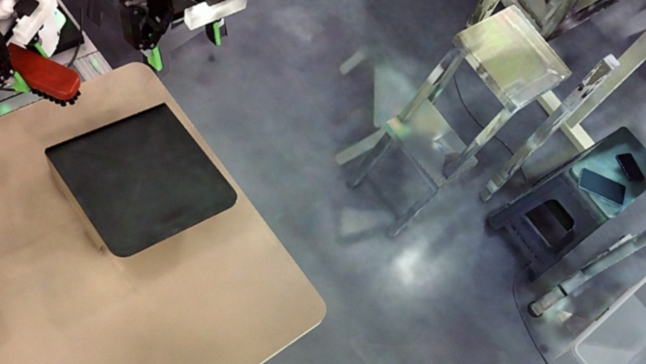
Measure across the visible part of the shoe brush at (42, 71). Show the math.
Real size ≈ 5.9 cm
Opposite edges: (33, 93), (49, 59)
Size in the image = √((49 - 33)² + (93 - 59)²) = 38 px
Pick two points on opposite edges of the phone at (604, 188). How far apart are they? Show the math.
Real size ≈ 15.6 cm
Opposite edges: (579, 177), (624, 197)
Size in the image = √((624 - 579)² + (197 - 177)²) = 49 px
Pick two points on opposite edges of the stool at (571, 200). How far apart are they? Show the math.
Real size ≈ 51.6 cm
Opposite edges: (518, 243), (643, 144)
Size in the image = √((643 - 518)² + (243 - 144)²) = 159 px
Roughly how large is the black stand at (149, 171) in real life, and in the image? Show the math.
Real size ≈ 21.8 cm
Opposite edges: (75, 208), (200, 147)
Size in the image = √((200 - 75)² + (208 - 147)²) = 139 px
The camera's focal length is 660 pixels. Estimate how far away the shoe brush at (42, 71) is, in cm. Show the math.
Depth = focal length · real size / size in the image = 660 · 5.9 / 38 = 102.5 cm
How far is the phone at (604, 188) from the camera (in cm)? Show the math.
Depth = focal length · real size / size in the image = 660 · 15.6 / 49 = 210.1 cm
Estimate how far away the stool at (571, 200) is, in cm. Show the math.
Depth = focal length · real size / size in the image = 660 · 51.6 / 159 = 214.2 cm
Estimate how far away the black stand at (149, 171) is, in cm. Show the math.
Depth = focal length · real size / size in the image = 660 · 21.8 / 139 = 103.5 cm
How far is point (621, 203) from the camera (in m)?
2.009
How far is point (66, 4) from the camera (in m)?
2.238
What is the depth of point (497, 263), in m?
2.379
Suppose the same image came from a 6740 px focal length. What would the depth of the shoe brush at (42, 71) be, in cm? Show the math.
Depth = focal length · real size / size in the image = 6740 · 5.9 / 38 = 1046.5 cm
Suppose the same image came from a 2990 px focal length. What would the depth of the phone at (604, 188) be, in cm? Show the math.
Depth = focal length · real size / size in the image = 2990 · 15.6 / 49 = 951.9 cm
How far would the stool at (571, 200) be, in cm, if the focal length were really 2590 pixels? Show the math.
Depth = focal length · real size / size in the image = 2590 · 51.6 / 159 = 840.5 cm
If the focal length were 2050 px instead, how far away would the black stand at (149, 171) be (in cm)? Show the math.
Depth = focal length · real size / size in the image = 2050 · 21.8 / 139 = 321.5 cm
